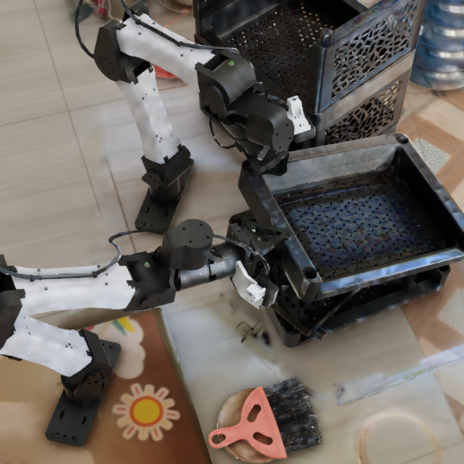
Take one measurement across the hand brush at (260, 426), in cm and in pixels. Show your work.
Actual span ≈ 18.9 cm
Endpoints: (211, 446), (311, 406)
Apparent span = √((311 - 211)² + (446 - 406)²) = 108 px
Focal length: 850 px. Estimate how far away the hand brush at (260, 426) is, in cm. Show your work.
Depth = focal length · actual span / apparent span = 850 · 18.9 / 108 = 148.7 cm
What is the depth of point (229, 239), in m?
1.333
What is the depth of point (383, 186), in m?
1.675
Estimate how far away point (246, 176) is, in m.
1.509
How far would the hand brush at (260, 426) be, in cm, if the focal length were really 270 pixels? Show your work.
Depth = focal length · actual span / apparent span = 270 · 18.9 / 108 = 47.2 cm
